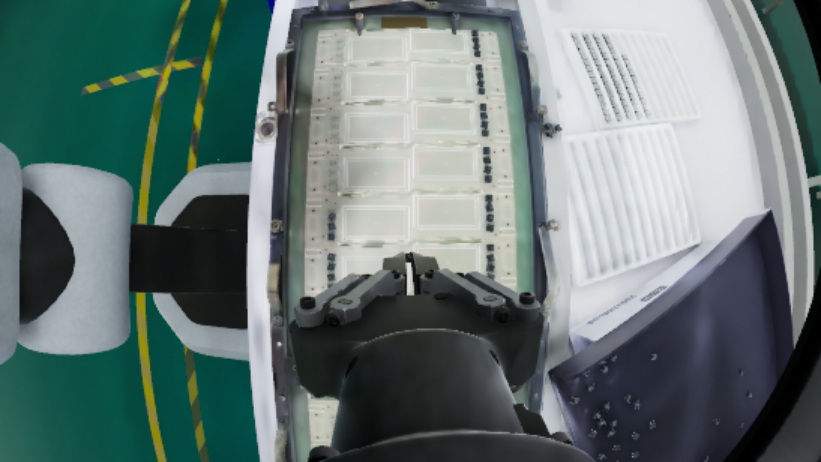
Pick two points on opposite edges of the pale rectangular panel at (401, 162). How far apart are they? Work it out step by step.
True size ≈ 18.6 cm
Edges: (308, 162), (511, 162)
Apparent size = 511 - 308 = 203 px
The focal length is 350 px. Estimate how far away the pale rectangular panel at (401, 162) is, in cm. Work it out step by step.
Depth = focal length * true size / apparent size = 350 * 18.6 / 203 = 32.1 cm
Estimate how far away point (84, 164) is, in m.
1.08
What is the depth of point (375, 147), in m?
0.31
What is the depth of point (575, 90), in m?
0.38
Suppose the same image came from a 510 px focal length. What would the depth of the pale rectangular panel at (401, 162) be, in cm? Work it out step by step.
Depth = focal length * true size / apparent size = 510 * 18.6 / 203 = 46.7 cm
